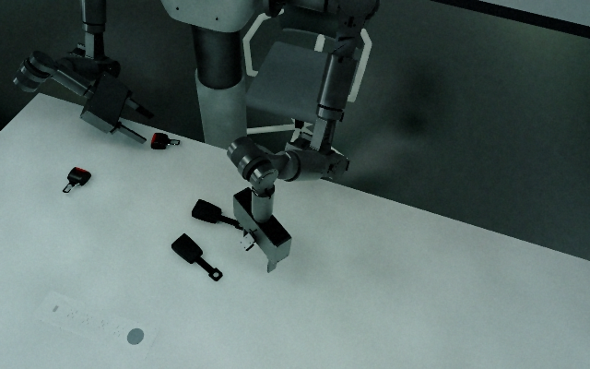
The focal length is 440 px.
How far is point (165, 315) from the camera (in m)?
1.088
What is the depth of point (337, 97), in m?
1.061
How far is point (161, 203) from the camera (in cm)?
127.5
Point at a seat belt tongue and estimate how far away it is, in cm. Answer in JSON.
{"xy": [161, 143], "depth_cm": 137.0}
